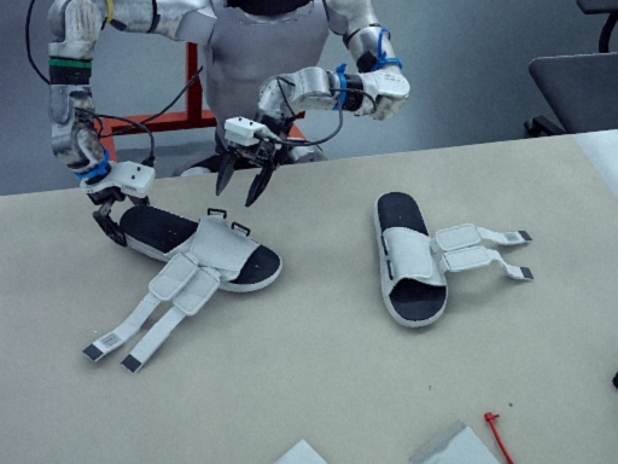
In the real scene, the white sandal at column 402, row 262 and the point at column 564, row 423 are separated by 0.34m, point to point.
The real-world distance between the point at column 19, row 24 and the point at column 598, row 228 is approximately 2.21m.
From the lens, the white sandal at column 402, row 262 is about 1.33m away.
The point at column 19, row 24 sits 2.94m from the camera.
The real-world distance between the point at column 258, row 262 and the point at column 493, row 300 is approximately 0.39m.
